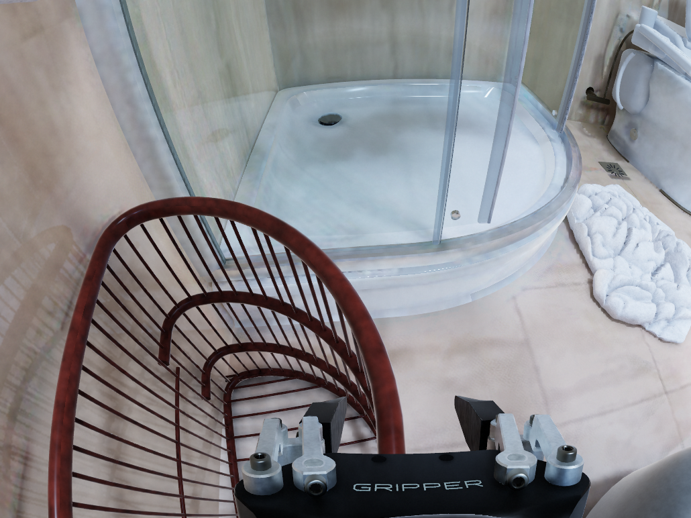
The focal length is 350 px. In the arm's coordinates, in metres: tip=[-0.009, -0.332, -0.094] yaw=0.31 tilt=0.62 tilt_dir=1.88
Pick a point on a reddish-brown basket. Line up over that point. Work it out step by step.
Reddish-brown basket: pixel (374, 368)
Going straight down, the gripper lands at: (400, 403)
Error right in the image ≈ -0.016 m
Error up in the image ≈ 0.020 m
Image right, in the arm's axes = (cos(yaw), sin(yaw)) = (cos(0.31), sin(0.31)) = (0.952, 0.305)
Image up, in the arm's axes = (-sin(yaw), cos(yaw)) = (-0.305, 0.952)
Move = error right · image right + error up · image up = -0.016 · (0.952, 0.305) + 0.020 · (-0.305, 0.952) = (-0.021, 0.014) m
Target = tip + move = (-0.009, -0.332) + (-0.021, 0.014) = (-0.030, -0.318) m
Distance to move = √((-0.021)² + 0.014²) = 0.025 m
Lined up before moving (within 0.02 m)? 0.025 ≥ 0.02, so no
